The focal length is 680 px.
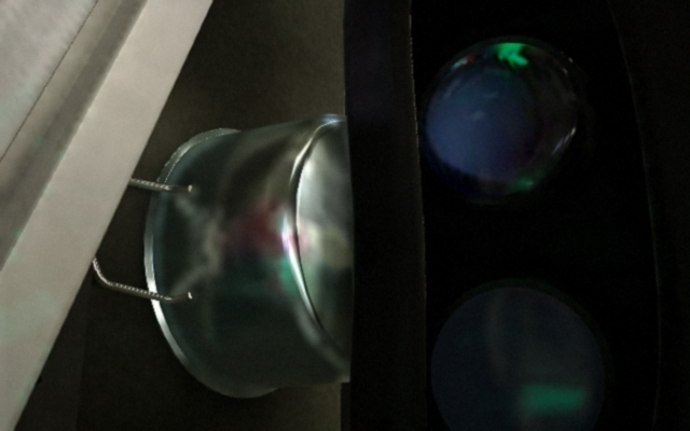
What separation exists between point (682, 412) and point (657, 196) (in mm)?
43

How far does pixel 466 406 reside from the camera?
0.18 m

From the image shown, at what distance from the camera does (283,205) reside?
0.18 meters

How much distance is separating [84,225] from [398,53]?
0.09 meters

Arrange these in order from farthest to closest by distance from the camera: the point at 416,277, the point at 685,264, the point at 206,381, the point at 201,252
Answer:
the point at 206,381 > the point at 201,252 > the point at 416,277 > the point at 685,264

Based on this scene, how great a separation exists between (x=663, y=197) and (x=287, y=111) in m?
0.17

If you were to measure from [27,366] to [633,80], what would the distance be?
5.20 inches

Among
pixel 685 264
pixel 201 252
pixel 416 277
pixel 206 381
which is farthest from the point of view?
pixel 206 381

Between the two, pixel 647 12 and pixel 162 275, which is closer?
pixel 647 12

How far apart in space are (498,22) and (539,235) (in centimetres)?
7.0

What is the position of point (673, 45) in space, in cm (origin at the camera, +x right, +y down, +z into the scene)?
(6.8, -3.5, 14.0)

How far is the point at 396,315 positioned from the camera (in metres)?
0.17

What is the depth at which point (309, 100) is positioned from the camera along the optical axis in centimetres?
29.5

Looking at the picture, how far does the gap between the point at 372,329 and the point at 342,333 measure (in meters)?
0.03

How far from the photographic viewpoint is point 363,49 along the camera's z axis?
179mm

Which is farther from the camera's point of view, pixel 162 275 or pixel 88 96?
pixel 162 275

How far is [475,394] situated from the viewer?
0.593ft

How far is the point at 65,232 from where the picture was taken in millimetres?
125

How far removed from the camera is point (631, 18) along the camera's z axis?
144 millimetres

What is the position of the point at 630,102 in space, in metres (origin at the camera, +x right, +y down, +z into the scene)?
(0.079, -0.031, 0.187)

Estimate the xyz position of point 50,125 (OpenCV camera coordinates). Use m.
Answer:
(-0.061, -0.018, 0.139)

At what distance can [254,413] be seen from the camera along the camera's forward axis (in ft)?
0.77

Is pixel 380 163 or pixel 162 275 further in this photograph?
pixel 162 275
